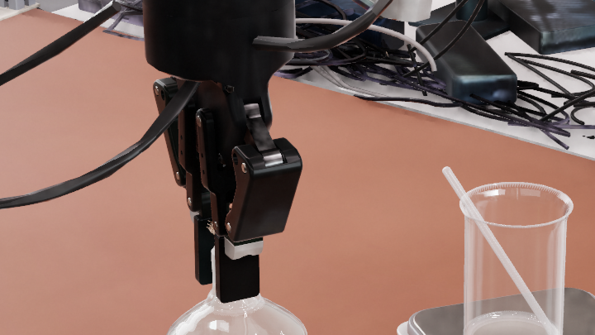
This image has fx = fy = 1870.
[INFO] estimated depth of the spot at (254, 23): 0.89 m
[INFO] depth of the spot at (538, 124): 1.70 m
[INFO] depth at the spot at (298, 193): 1.59 m
